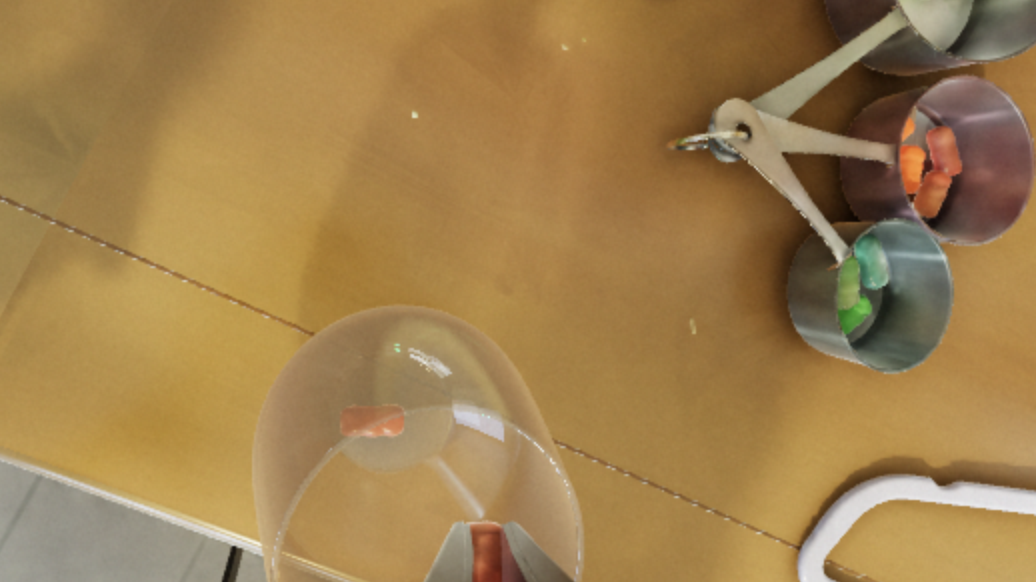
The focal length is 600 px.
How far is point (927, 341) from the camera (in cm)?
25.6
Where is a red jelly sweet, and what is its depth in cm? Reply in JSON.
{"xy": [945, 149], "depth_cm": 27.6}
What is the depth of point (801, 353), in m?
0.271
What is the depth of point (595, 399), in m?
0.252
